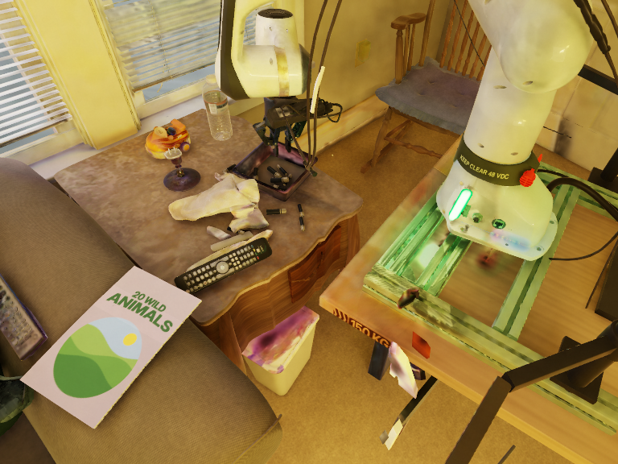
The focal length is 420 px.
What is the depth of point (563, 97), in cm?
221.3
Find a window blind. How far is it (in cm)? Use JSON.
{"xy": [125, 23], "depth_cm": 114.3}
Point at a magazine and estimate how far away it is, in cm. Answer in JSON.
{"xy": [85, 377], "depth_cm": 64.2}
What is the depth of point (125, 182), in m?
1.117
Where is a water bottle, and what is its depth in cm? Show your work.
Location: (221, 129)
Edges: (211, 83), (224, 140)
Size in the image = sqrt((224 - 211)**2 + (140 - 83)**2) = 58 px
Physical size ~ 17.0 cm
Distance from the camera = focal length * physical size / size in the image = 420 * 17.0 / 58 = 123.1 cm
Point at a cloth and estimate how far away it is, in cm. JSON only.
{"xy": [241, 200], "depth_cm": 101.8}
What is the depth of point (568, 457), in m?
0.587
